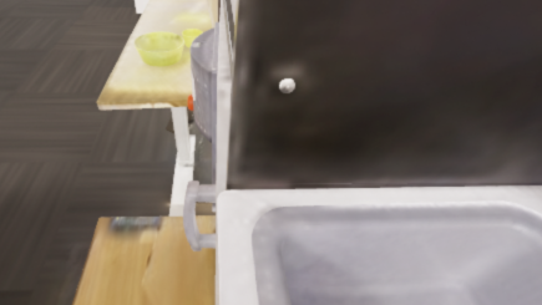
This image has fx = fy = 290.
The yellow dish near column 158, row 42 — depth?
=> ~71 cm
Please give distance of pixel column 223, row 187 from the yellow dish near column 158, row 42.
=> ~63 cm
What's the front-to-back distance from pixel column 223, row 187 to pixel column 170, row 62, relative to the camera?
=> ~45 cm
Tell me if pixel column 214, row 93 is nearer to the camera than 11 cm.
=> no
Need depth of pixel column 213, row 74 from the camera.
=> ~24 cm
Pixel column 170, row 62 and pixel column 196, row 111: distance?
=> ~42 cm
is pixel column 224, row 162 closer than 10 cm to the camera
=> no
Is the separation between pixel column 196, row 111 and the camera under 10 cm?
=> no
